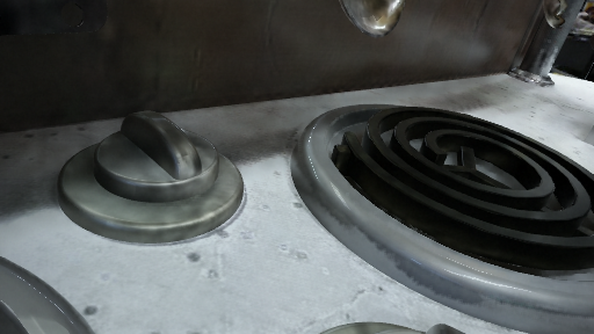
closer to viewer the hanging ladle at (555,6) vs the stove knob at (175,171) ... the stove knob
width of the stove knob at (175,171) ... 0.023 metres
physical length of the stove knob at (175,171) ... 0.034 metres
